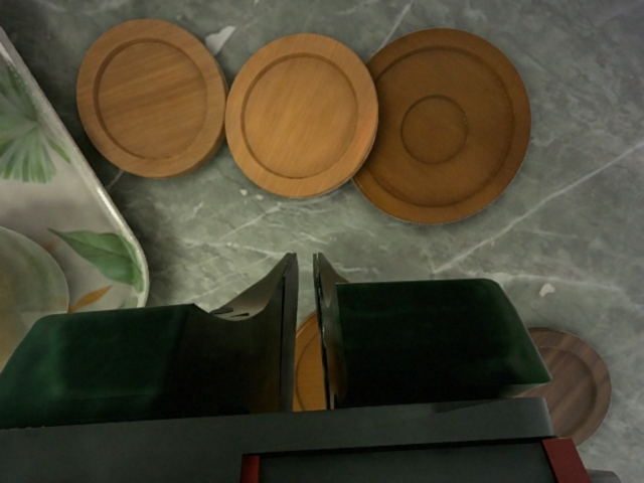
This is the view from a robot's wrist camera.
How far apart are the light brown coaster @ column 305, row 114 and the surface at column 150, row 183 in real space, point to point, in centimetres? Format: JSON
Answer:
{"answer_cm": 11.0}
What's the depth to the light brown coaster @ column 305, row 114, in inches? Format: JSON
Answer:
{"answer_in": 6.4}
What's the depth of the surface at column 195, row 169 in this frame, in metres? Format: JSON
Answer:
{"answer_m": 0.178}
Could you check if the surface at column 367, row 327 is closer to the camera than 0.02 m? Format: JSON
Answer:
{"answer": false}
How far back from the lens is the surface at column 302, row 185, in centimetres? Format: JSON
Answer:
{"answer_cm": 16.2}
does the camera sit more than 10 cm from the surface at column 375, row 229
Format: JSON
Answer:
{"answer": true}
